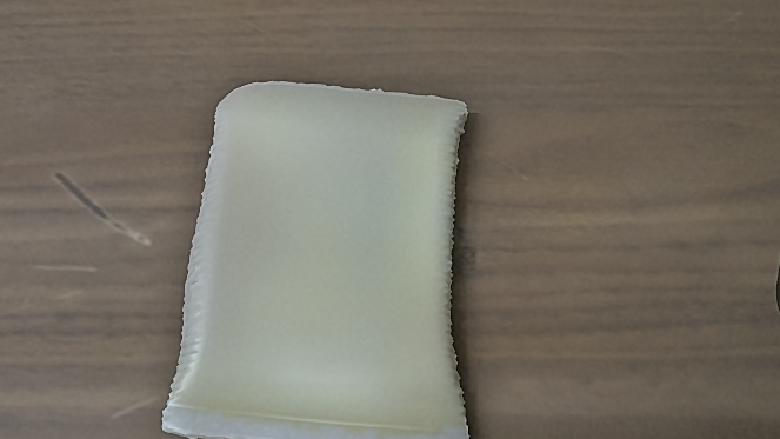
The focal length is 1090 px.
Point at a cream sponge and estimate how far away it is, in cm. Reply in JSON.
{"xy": [285, 253], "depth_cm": 30.5}
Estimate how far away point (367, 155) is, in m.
0.317
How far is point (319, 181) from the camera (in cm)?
31.4
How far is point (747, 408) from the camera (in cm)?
30.0
